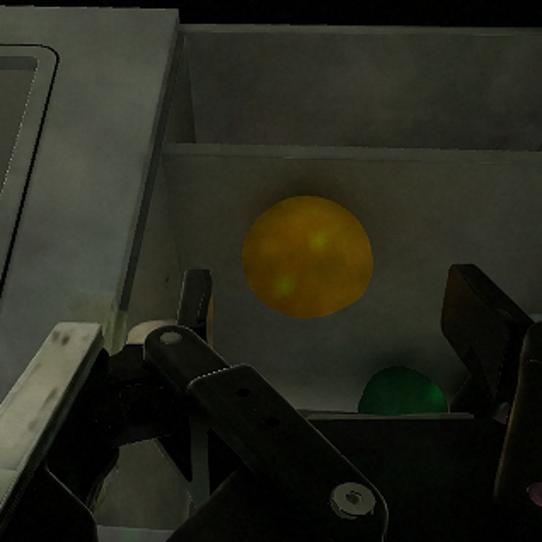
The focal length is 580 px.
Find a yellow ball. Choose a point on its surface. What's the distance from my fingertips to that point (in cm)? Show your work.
Where the fingertips would meet: pixel (323, 284), depth ≈ 17.3 cm
Yellow ball: pixel (299, 254), depth ≈ 26.7 cm
Forward = object depth - fingertip depth = 26.7 - 17.3 = 9.4 cm
Right of the fingertips ≈ 0.6 cm
Down from the fingertips ≈ -1.4 cm
Total distance = √(forward² + right² + down²) = √(9.4² + 0.6² + (-1.4)²) = 9.5 cm
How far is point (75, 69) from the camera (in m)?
0.309
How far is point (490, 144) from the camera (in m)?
0.393
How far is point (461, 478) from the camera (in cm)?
8.6
